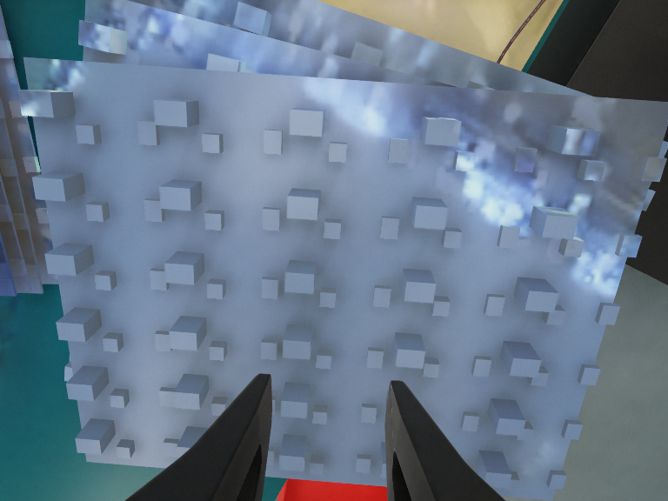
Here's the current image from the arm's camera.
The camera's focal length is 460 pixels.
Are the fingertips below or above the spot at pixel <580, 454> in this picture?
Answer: Above
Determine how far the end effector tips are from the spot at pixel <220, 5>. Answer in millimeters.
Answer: Approximately 129 millimeters
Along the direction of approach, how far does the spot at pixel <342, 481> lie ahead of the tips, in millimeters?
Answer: Approximately 42 millimeters
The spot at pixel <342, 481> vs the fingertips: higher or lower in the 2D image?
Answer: Lower
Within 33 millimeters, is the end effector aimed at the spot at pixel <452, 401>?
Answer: No
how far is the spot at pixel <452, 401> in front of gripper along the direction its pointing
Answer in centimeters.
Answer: Approximately 4.7 centimeters
